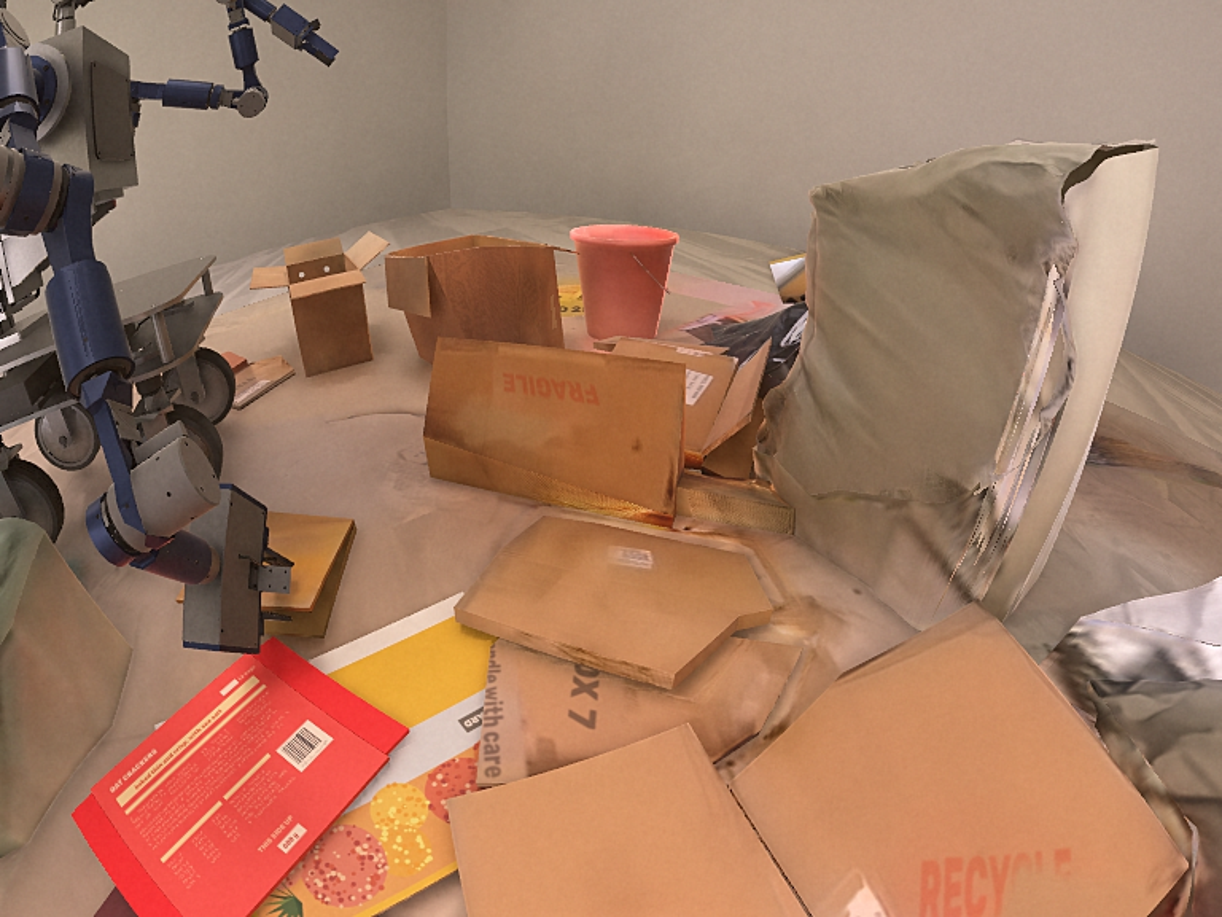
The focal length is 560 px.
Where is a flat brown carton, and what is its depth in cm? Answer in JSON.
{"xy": [618, 616], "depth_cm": 58.6}
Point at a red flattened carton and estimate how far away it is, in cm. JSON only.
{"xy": [217, 811], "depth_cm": 33.9}
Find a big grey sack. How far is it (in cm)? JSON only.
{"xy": [1044, 241], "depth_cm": 35.8}
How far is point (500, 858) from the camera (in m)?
0.350
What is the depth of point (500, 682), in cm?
52.6
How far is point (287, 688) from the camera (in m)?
0.477
